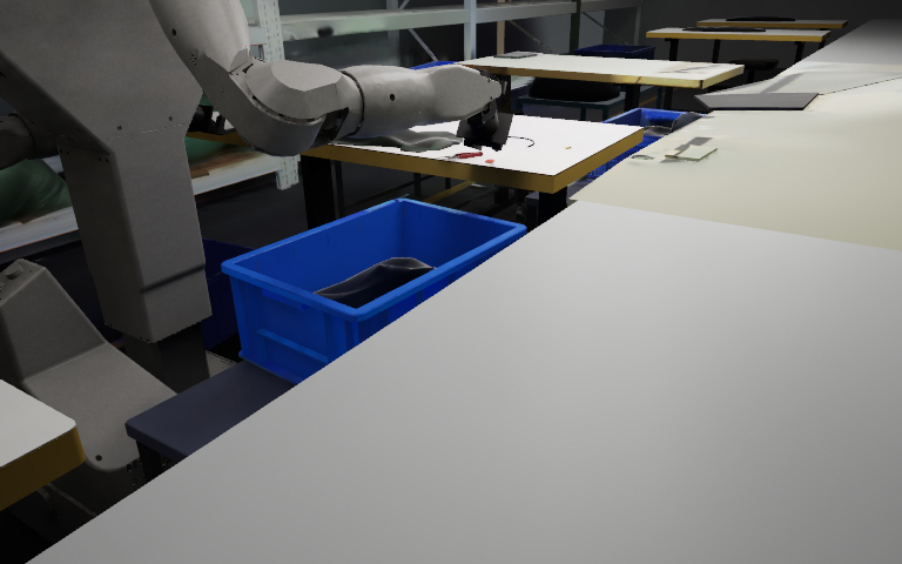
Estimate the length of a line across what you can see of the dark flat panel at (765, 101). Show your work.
Actual size ≈ 35.5 cm
Opposite edges: (697, 101), (811, 101)
Size in pixels = 811 - 697 = 114 px
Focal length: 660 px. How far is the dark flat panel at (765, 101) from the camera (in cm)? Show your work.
Distance = focal length × actual size / size in pixels = 660 × 35.5 / 114 = 205.5 cm
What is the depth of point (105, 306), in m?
1.386
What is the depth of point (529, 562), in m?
0.476
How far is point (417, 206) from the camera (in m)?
1.451
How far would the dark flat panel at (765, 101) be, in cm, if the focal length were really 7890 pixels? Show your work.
Distance = focal length × actual size / size in pixels = 7890 × 35.5 / 114 = 2457.0 cm
